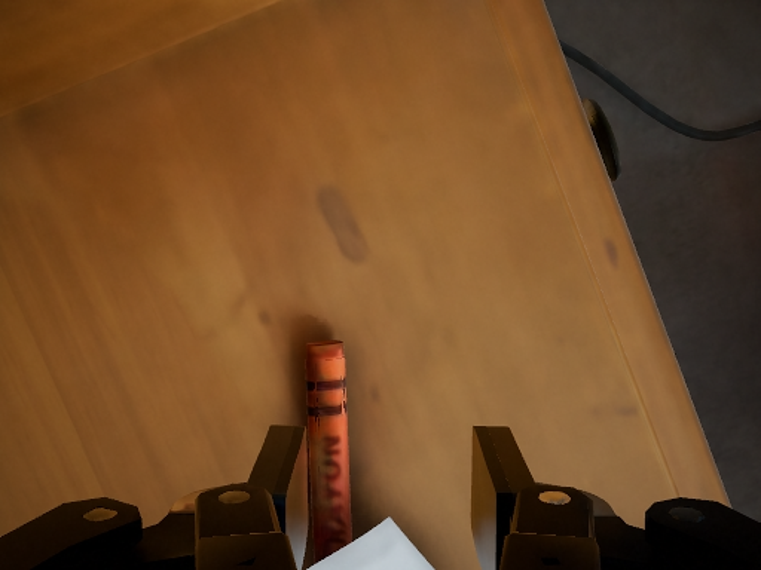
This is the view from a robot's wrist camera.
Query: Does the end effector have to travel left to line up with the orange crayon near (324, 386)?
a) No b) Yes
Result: b) Yes
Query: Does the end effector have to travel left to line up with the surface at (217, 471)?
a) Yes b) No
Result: a) Yes
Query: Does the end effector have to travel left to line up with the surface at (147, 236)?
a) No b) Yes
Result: b) Yes
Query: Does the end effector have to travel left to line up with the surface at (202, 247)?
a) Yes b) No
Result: a) Yes
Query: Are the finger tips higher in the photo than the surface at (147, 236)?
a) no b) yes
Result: a) no
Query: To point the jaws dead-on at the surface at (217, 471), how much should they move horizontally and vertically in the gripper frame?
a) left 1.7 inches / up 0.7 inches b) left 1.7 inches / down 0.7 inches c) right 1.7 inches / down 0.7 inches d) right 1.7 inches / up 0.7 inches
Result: b) left 1.7 inches / down 0.7 inches
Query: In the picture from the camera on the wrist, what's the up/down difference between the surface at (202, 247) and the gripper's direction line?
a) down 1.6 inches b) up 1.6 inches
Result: b) up 1.6 inches
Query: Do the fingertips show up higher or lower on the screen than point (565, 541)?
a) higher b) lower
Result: a) higher
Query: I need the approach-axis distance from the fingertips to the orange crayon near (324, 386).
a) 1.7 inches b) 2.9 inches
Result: a) 1.7 inches
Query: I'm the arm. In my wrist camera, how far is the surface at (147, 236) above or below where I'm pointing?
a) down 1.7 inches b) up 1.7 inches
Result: b) up 1.7 inches
